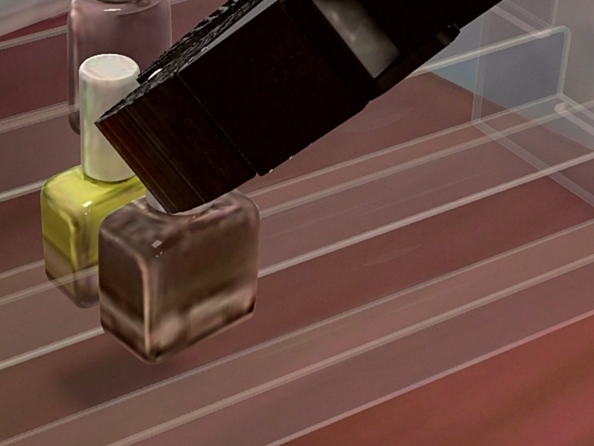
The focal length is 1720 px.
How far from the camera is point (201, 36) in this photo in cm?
38.1

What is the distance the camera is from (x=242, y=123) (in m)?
0.335

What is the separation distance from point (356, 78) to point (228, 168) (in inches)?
1.39

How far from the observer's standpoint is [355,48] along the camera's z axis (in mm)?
321

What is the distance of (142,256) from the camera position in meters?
0.384

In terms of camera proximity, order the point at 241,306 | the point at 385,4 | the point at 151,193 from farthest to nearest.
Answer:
the point at 241,306 → the point at 151,193 → the point at 385,4

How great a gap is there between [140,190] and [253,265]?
6.6 centimetres

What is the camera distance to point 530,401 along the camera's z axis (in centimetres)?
50.3

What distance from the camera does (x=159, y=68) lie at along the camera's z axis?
38.9 centimetres

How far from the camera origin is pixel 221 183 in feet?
1.139

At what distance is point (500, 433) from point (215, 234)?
0.136 m

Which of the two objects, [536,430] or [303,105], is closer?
[303,105]

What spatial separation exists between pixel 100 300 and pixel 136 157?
0.166 feet

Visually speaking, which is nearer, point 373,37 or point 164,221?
point 373,37

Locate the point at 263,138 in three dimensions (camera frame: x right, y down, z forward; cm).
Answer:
(-0.7, -1.6, 33.5)

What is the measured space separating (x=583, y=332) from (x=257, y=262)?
0.160m

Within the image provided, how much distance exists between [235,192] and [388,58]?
0.293 ft

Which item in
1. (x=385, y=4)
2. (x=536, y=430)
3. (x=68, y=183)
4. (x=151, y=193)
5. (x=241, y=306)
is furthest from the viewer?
(x=536, y=430)

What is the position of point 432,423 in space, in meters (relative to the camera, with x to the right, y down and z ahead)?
(0.039, 0.057, 0.493)

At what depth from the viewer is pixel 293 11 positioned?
0.322 meters

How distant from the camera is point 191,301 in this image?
1.305 ft

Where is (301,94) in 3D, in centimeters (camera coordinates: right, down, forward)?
(0.1, -2.4, 32.8)

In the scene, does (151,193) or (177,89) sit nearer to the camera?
(177,89)
